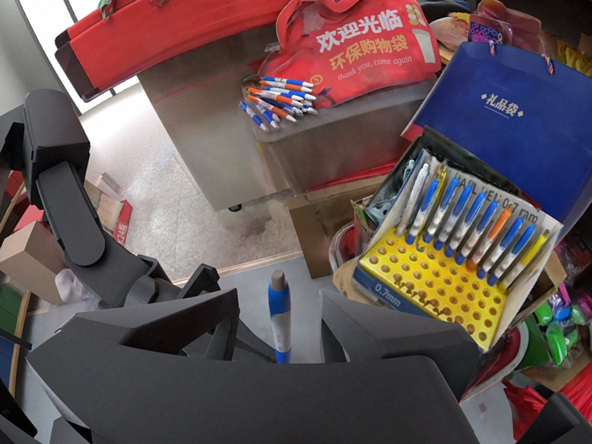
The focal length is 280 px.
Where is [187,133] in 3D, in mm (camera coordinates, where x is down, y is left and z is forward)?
(-222, 274, 635)

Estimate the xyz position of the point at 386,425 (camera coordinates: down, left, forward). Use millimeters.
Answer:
(23, -10, 25)

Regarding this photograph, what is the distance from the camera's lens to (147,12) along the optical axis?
0.287 meters

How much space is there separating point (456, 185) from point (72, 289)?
103.2cm

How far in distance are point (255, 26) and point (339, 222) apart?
42.7 centimetres

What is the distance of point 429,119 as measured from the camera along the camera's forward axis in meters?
0.381

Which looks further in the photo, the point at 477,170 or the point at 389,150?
the point at 389,150

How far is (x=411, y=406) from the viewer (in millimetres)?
27

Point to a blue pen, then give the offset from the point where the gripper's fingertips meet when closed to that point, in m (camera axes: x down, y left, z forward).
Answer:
(284, 333), offset (0.022, -0.002, 0.016)

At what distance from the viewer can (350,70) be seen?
0.381 meters

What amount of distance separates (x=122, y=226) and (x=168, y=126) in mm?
700

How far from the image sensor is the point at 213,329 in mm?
222

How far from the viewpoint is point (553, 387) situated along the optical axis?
0.273 meters

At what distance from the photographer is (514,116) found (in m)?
0.250

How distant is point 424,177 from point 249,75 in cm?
48.5

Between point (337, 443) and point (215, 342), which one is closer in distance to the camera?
point (337, 443)

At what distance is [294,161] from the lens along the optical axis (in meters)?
0.475

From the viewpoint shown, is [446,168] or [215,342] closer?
[215,342]
